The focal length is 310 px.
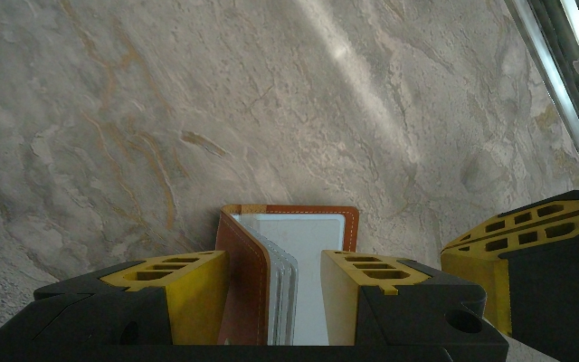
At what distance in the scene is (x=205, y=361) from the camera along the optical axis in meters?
0.042

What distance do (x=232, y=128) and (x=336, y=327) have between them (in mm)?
112

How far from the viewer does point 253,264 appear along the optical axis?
114 mm

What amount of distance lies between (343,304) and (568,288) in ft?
0.304

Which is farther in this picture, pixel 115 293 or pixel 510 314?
pixel 510 314

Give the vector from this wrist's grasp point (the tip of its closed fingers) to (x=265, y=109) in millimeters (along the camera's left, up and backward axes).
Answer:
(7, 73, -40)

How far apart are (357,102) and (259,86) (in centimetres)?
5.8

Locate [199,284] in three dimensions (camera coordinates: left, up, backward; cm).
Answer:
(2.6, -3.0, -8.9)

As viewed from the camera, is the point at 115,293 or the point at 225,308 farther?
the point at 225,308

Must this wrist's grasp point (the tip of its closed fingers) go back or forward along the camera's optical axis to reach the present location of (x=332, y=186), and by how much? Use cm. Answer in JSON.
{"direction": "forward", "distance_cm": 5.7}

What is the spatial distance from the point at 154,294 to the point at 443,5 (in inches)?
8.29

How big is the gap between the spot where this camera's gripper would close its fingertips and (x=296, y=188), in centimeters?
6.1

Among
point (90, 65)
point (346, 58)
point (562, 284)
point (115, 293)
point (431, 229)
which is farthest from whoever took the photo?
point (431, 229)

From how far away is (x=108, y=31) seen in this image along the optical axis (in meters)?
0.146

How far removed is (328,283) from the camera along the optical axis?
0.107 meters

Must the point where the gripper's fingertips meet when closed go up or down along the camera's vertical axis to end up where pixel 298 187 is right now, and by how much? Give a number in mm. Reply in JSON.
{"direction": "up", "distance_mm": 30}

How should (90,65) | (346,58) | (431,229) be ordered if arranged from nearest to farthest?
(90,65)
(346,58)
(431,229)

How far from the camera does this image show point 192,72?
157 millimetres

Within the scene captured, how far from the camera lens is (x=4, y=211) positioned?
14.8 centimetres

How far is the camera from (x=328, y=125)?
7.04 inches

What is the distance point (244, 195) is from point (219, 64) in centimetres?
7.1

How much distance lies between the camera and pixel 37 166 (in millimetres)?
148

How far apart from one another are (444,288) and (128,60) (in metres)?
0.161

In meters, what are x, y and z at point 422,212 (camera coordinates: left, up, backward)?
(-0.088, -0.021, -0.204)

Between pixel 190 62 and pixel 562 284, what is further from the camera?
pixel 190 62

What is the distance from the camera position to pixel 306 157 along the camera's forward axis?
179 millimetres

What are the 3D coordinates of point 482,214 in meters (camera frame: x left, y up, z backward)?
(-0.135, -0.024, -0.217)
